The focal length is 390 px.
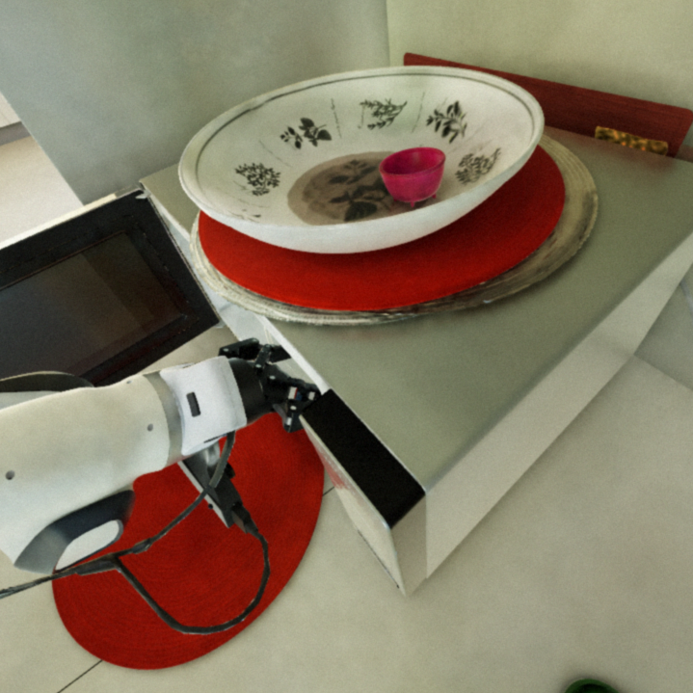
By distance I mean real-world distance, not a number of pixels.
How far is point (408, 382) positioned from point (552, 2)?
0.481 metres

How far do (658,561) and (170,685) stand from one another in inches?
21.03

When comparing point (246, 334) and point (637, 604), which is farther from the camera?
point (246, 334)

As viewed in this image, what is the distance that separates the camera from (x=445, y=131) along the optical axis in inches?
16.07

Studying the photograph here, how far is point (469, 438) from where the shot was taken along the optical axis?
9.26 inches

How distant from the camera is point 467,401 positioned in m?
0.249

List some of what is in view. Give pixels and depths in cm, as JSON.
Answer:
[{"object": "white bowl", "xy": [273, 187], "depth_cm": 40.5}, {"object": "pink container", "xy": [406, 168], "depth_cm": 36.3}]

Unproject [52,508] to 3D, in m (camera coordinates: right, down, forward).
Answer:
(-0.203, 0.109, 0.287)

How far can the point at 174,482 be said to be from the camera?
578mm

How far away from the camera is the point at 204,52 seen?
20.22 inches

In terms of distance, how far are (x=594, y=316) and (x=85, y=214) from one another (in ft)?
1.876

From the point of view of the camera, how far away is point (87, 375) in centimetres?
62.8

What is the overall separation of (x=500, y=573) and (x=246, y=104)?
59.9 centimetres

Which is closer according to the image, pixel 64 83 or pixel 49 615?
pixel 64 83

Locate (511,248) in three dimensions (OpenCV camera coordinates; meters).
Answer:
(0.135, -0.082, 0.306)

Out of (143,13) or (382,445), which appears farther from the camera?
(143,13)

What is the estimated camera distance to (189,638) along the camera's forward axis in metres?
0.466

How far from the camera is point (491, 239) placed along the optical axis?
317 millimetres
